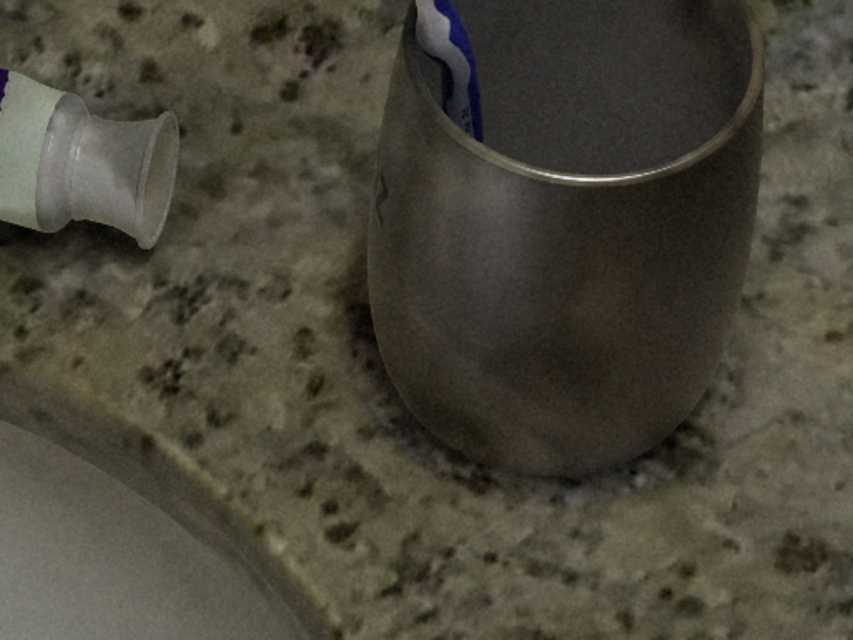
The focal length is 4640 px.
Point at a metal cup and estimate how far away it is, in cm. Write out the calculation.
Location: (601, 118)
Edges: (374, 170), (754, 218)
Size in pixels = √((754 - 374)² + (218 - 170)²) = 383 px
True size ≈ 8.4 cm
Depth = focal length × true size / size in pixels = 4640 × 8.4 / 383 = 101.8 cm
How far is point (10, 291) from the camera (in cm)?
110.5
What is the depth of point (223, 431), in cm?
107.7
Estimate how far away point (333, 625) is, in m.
1.041
